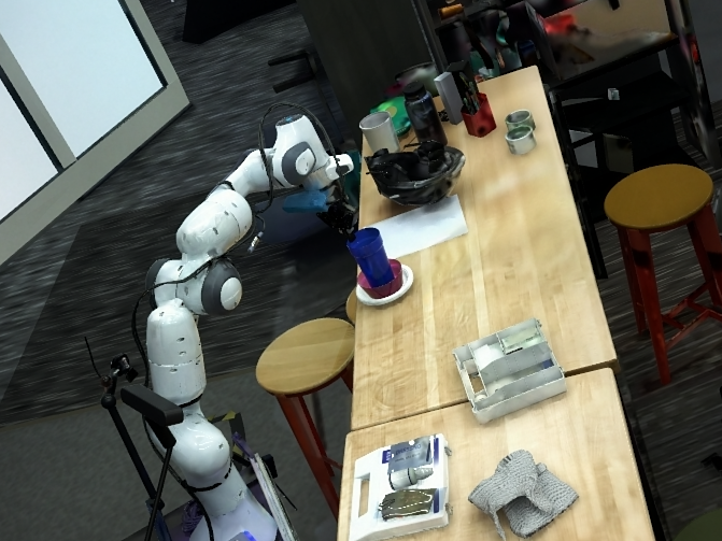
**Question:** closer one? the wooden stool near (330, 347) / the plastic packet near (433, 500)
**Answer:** The plastic packet is nearer.

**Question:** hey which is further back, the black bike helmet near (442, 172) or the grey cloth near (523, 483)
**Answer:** The black bike helmet is the farther one.

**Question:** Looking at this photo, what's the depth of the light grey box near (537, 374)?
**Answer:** It's about 2.17 meters away.

